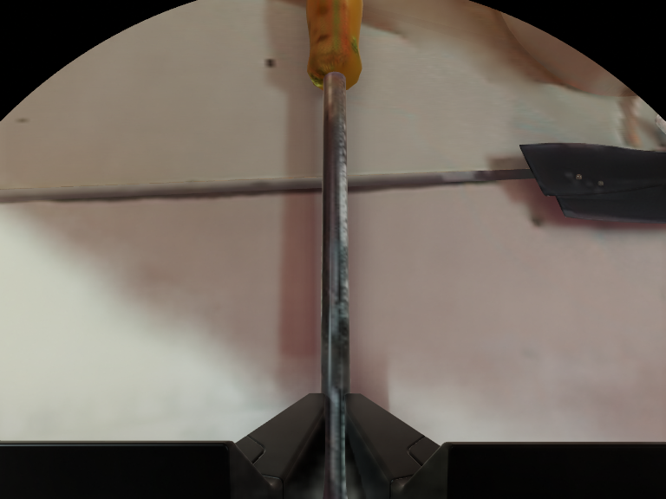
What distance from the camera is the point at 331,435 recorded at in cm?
10.7

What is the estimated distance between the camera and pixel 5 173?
13.4 centimetres

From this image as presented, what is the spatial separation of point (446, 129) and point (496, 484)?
0.458ft

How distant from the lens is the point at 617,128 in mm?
175

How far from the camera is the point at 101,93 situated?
14.9cm

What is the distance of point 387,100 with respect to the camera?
0.16m

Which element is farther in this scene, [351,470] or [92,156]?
[92,156]

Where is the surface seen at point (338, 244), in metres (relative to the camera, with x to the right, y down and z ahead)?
(0.002, -0.001, 0.125)

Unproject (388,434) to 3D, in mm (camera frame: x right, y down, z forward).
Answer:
(10, 32, 80)

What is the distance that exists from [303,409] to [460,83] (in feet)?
0.44

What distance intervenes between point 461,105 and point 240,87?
0.08 m

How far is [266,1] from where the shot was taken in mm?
175

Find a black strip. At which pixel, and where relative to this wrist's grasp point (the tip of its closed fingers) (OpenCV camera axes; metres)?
(570, 176), offset (0.077, -0.065, 0.037)

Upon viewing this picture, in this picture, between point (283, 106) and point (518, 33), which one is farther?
point (518, 33)

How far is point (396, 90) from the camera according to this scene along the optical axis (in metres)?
0.17

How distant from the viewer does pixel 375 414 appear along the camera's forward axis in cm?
9.2

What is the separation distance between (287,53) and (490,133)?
3.09 inches

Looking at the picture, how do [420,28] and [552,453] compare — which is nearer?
[552,453]
